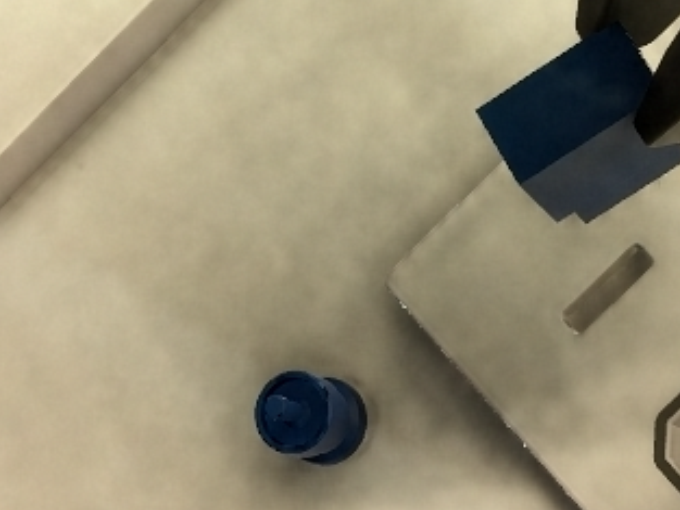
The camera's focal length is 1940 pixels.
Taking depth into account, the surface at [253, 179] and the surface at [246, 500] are 2.2 inches apart.
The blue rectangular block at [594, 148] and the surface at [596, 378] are 2.6 inches apart.
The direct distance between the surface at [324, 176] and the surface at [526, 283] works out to 1.8 inches.
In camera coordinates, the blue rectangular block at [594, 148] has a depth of 9.4 inches.
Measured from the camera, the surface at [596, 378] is 11.6 inches away.
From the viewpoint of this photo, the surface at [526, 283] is 11.9 inches away.
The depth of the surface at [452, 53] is 12.8 inches.
